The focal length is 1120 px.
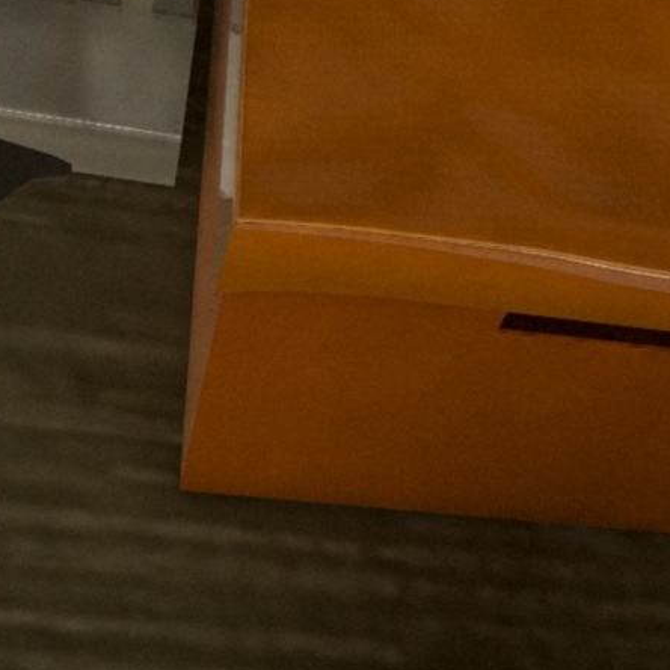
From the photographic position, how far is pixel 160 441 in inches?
18.07

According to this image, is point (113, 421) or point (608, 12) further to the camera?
point (113, 421)

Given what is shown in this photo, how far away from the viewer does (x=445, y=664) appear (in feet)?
1.416

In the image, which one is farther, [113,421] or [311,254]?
[113,421]

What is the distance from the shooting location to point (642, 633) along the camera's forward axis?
457 millimetres

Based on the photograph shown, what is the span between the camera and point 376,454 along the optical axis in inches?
16.82

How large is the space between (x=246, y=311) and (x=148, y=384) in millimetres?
135

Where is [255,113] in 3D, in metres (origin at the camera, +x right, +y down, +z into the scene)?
(-0.025, -0.069, 0.349)

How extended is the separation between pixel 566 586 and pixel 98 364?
213 mm

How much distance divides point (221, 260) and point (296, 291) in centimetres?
2.6

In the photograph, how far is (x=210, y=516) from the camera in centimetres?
44.5

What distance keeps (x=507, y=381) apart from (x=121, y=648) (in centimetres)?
16.9

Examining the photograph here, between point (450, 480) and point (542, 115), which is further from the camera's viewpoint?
point (450, 480)

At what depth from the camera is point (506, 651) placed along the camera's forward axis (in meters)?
0.440

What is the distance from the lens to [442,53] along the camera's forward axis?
15.18 inches

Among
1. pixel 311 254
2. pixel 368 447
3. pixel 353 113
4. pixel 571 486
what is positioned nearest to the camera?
pixel 311 254

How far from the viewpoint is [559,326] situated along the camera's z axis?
53.7 centimetres

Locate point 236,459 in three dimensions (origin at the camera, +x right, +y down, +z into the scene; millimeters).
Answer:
(-38, 47, 428)

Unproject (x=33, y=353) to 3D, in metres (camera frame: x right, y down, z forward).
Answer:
(-0.127, 0.008, 0.469)

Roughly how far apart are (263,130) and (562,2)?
142 millimetres

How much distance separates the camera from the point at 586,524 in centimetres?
47.9

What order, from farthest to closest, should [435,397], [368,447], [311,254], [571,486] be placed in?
1. [571,486]
2. [368,447]
3. [435,397]
4. [311,254]

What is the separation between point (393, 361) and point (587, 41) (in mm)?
141
